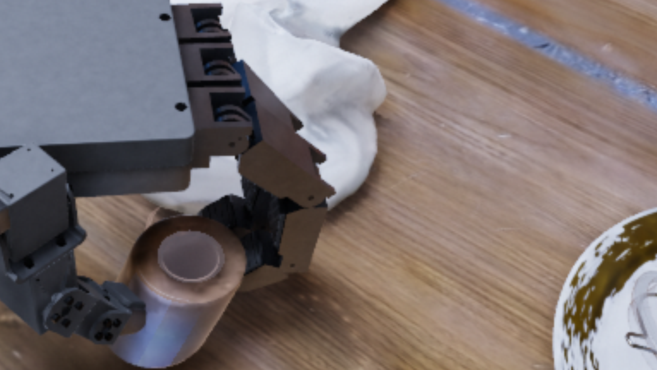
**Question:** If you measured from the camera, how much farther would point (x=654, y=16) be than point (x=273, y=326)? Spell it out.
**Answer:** two hundred eighteen millimetres

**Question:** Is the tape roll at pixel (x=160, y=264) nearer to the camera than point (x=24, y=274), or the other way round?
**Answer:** point (x=24, y=274)

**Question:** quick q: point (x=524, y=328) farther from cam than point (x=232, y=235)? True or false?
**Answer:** true

